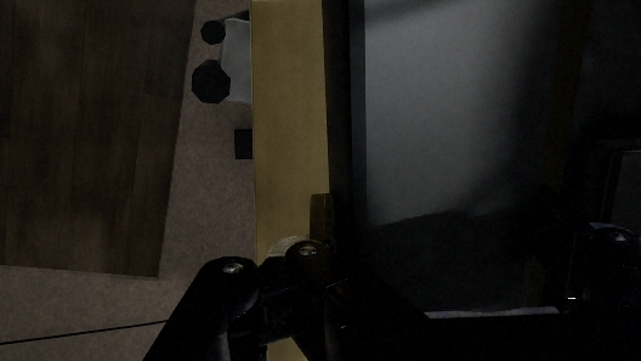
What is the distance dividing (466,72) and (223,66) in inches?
7.61

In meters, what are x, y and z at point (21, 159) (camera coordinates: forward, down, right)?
(1.281, -0.055, -0.786)

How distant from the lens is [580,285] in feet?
0.412

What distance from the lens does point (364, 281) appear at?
3.91 inches

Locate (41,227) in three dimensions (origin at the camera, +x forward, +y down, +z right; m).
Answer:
(1.347, 0.130, -0.769)

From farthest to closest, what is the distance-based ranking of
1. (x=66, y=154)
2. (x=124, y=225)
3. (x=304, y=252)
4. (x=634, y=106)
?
(x=124, y=225) > (x=66, y=154) > (x=634, y=106) > (x=304, y=252)

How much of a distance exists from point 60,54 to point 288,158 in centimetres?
117.3

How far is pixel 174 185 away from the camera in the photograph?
1.365 m

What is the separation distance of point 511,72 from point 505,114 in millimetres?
12

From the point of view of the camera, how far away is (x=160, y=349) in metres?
0.091

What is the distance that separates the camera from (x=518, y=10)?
0.410 feet

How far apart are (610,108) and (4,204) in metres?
1.477

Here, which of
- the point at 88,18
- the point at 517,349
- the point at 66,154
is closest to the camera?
the point at 517,349

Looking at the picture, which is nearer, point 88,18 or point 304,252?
point 304,252

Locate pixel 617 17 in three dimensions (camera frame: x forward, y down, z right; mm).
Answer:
(197, -71, 130)

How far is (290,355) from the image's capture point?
1.058ft

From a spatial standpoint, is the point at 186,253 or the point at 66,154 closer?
the point at 66,154

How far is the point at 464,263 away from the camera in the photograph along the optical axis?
0.489 feet

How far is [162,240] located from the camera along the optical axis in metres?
1.419

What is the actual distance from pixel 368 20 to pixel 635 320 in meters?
0.088

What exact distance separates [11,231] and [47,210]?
112 millimetres

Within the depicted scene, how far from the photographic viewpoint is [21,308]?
1401mm

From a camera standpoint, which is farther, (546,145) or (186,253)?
(186,253)
